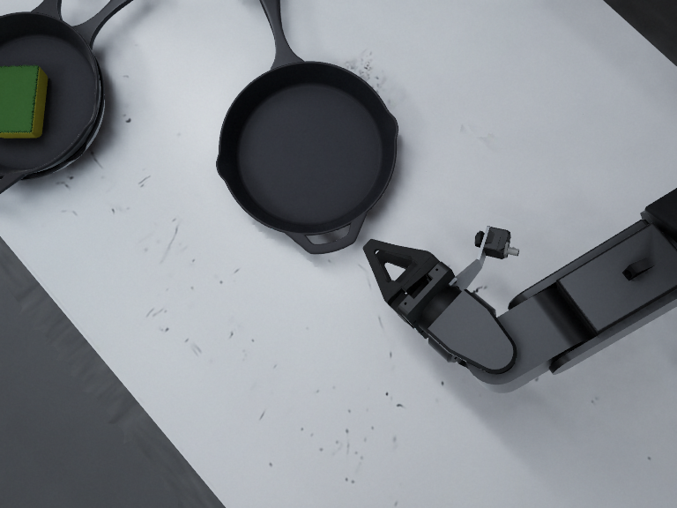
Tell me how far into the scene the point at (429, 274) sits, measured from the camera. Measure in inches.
22.2 in.

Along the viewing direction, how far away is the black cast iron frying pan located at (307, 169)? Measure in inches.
29.6 in.

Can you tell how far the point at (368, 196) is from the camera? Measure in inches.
29.2 in.

